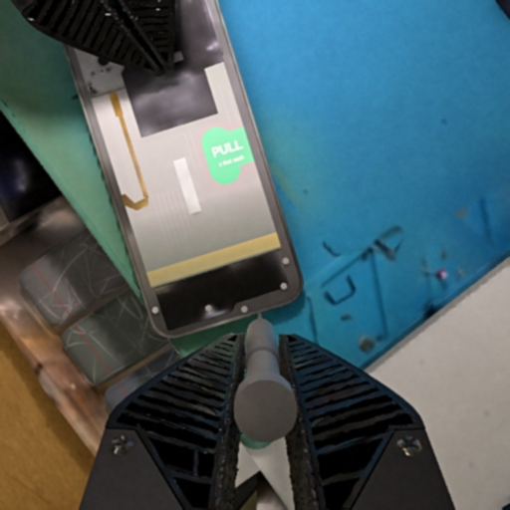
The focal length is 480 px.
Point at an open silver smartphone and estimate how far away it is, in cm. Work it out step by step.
Position in the image: (199, 123)
Edges: (108, 190), (261, 143)
Span in pixels = √((261 - 108)² + (190 - 143)²) = 160 px
Real span ≈ 7.0 cm
Distance from the camera = focal length × real span / span in pixels = 480 × 7.0 / 160 = 21.0 cm
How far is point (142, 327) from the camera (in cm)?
29.7
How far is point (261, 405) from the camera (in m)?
0.10
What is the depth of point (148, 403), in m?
0.11
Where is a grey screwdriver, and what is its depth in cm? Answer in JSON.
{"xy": [263, 412], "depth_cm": 9.7}
